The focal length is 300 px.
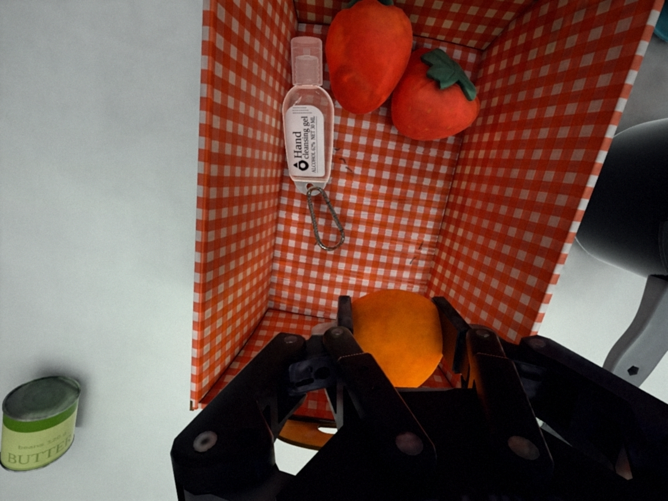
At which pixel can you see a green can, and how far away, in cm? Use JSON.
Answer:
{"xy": [47, 434], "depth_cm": 24.7}

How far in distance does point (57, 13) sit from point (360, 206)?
24.5 centimetres

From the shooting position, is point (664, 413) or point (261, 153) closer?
point (664, 413)

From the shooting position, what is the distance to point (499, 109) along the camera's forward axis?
185mm

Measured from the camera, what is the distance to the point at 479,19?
18.0 cm

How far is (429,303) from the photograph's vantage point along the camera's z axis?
0.153 metres

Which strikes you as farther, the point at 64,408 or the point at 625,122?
the point at 64,408

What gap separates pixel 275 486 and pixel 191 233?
0.213 meters

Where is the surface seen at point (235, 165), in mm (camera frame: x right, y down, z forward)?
(-51, -44, 156)

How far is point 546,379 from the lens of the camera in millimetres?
110

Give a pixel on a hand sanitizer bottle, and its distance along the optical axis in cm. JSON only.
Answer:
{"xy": [310, 114], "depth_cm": 19.0}

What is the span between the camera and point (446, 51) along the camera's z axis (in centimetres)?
20.0

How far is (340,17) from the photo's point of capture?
0.164 m

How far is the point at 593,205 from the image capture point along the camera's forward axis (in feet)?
0.678

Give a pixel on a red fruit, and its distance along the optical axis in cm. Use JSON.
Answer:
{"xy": [422, 115], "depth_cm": 17.1}

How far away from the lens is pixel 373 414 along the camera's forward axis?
0.248 feet

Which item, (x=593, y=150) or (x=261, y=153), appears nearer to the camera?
(x=593, y=150)

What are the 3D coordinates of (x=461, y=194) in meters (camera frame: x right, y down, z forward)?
(0.091, -0.040, 0.214)

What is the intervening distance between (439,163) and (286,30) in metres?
0.134

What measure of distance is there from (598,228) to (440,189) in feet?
0.354
